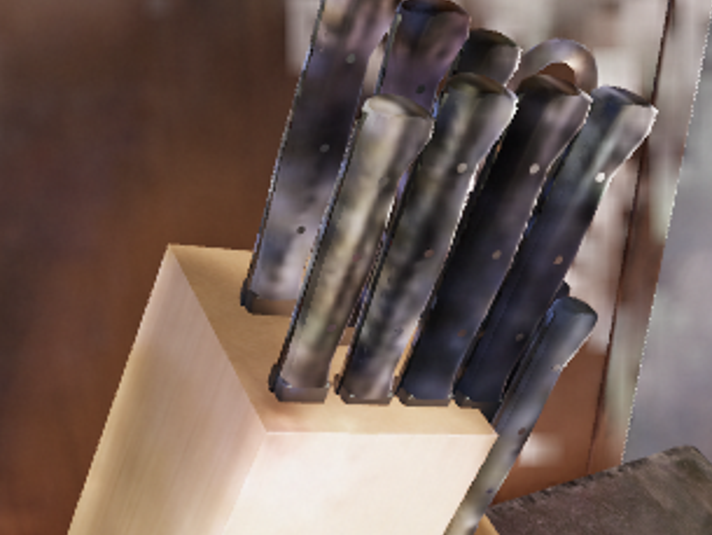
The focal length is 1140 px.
From the lens, the surface at (325, 19) is about 35.2 centimetres away.
The knife at pixel (344, 232) has a depth from the camera of 33.4 centimetres.
The range from the camera to the surface at (584, 204) is 36.8 centimetres.
The depth of the surface at (423, 22) is 34.4 centimetres.
The range from the camera to the surface at (290, 428) is 35.4 centimetres.
